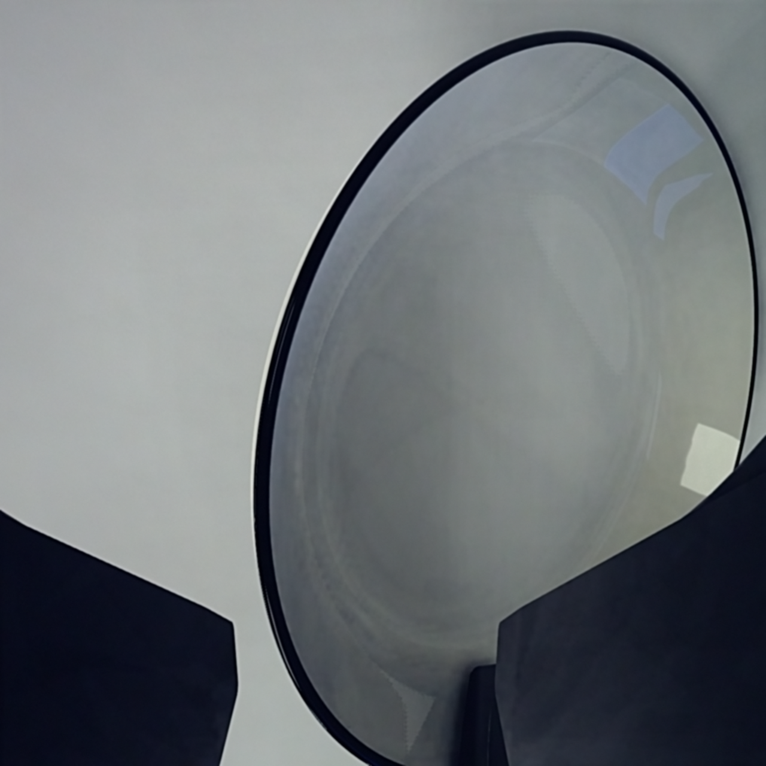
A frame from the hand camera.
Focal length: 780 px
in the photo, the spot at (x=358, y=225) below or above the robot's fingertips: above
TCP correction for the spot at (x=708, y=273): right by 10 cm, up by 2 cm
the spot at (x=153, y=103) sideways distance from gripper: left by 8 cm
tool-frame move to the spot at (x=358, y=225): left by 0 cm, up by 5 cm, forward by 7 cm
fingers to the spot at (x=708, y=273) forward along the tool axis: 14 cm
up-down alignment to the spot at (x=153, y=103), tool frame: up by 7 cm
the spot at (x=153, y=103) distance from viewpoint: 26 cm
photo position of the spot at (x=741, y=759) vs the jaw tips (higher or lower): lower
